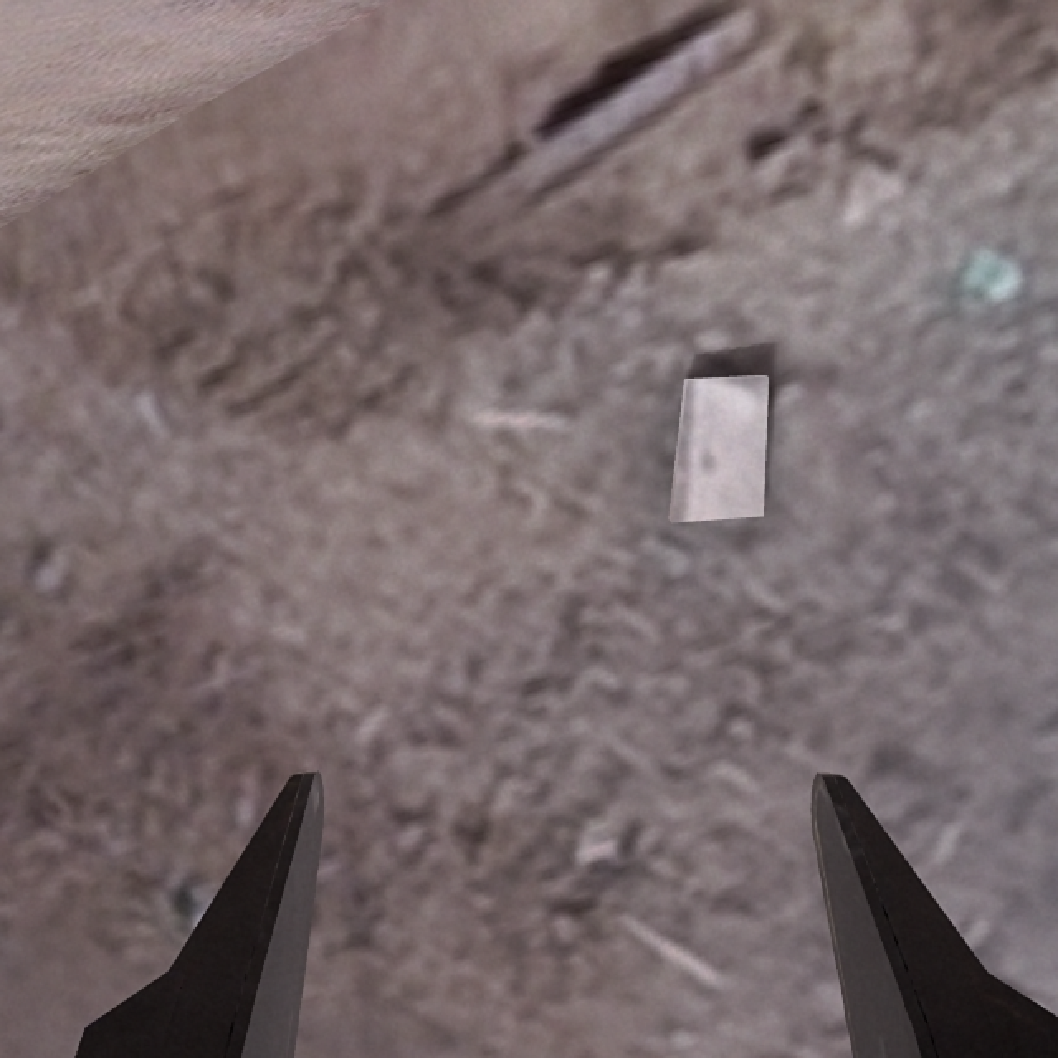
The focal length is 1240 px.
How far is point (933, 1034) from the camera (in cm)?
9.4
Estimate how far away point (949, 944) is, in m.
0.10
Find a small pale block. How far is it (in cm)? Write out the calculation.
Pixel: (701, 486)
Opposite edges: (716, 519), (721, 376)
Size in the image = sqrt((721 - 716)^2 + (519 - 376)^2) = 143 px
Real size ≈ 2.5 cm
Depth = focal length * real size / size in the image = 1240 * 2.5 / 143 = 21.7 cm
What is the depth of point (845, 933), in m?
0.12
